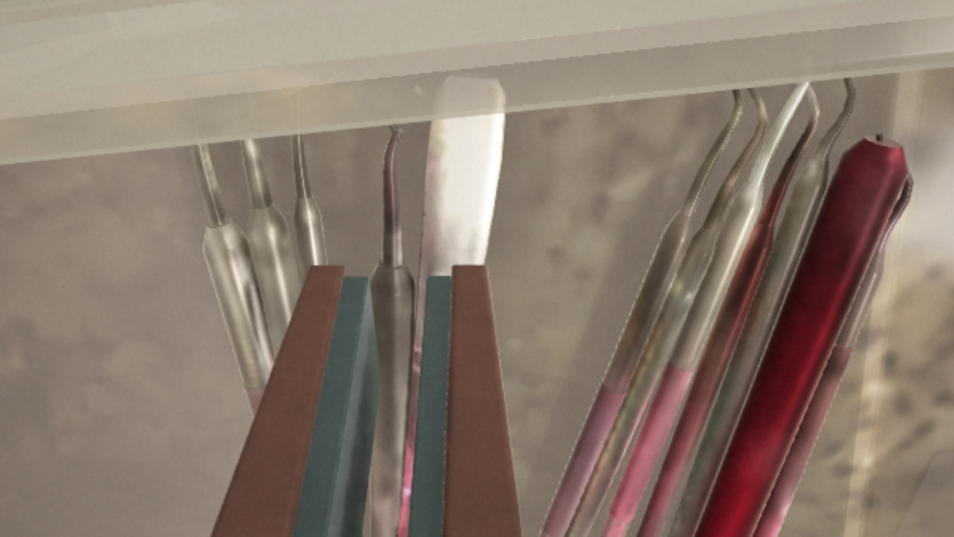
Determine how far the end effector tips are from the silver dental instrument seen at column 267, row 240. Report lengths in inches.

Approx. 1.3 inches

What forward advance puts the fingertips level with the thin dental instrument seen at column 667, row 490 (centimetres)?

Approx. 1.3 centimetres

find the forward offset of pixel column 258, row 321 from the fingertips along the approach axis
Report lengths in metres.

Approx. 0.023 metres

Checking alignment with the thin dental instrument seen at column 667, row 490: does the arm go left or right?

Right

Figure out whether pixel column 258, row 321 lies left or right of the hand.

Left

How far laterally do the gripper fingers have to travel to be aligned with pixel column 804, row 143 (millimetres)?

57 millimetres right

